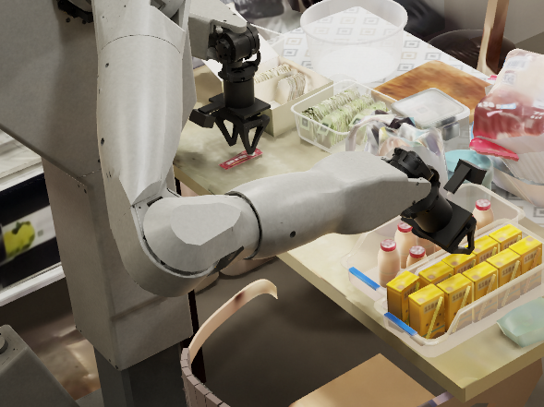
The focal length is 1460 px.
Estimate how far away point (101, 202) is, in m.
2.350
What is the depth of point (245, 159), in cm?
276.2
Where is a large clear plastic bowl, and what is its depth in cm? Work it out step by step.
Position in the image: (343, 29)
Edge pixels: (302, 29), (402, 45)
Apparent size = √((402 − 302)² + (45 − 29)²) = 101 px
Actual size ≈ 20.9 cm
Distance from the camera = focal length × actual size ÷ apparent size = 1460 × 20.9 ÷ 101 = 302.1 cm
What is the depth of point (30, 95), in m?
2.187
